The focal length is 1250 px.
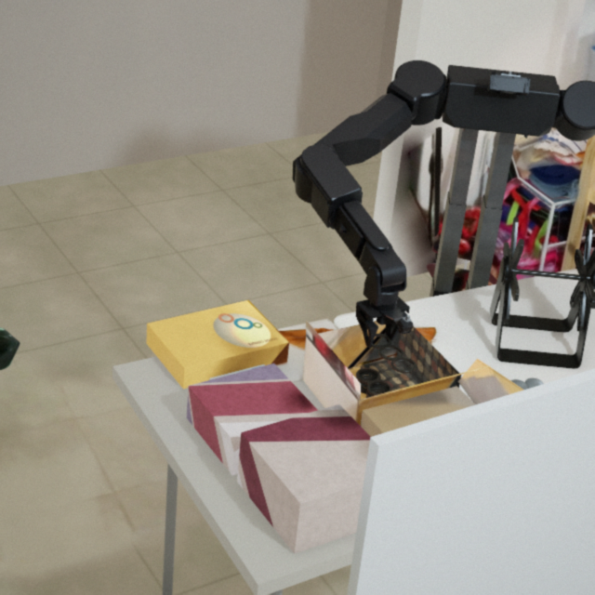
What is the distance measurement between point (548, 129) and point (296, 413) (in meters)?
0.969

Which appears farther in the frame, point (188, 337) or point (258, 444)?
point (188, 337)

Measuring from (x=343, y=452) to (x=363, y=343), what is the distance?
0.481 metres

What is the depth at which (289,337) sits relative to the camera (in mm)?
2980

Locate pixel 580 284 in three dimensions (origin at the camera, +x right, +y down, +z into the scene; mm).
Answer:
(673, -32, 2976)

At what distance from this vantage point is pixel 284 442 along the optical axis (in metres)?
2.438

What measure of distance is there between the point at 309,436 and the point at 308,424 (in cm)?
3.9

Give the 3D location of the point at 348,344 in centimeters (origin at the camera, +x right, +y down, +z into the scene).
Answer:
(11.5, 10.7, 284.5)

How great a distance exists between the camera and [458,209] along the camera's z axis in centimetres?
325.6

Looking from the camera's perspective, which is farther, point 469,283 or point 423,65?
point 469,283

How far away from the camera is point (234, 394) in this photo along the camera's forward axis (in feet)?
8.615

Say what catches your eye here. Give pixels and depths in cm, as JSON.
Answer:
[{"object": "ring strip", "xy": [391, 359], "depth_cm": 270.4}, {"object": "black star-shaped rack", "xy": [512, 256], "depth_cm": 294.1}, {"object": "product carton", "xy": [243, 423], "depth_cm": 254.4}]

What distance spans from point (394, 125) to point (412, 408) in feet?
2.351

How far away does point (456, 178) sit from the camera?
321.2 centimetres

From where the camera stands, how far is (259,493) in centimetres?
243.5

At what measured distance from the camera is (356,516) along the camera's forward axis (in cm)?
239.7

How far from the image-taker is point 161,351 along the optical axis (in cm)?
283.9

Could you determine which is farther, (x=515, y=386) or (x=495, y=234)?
(x=495, y=234)
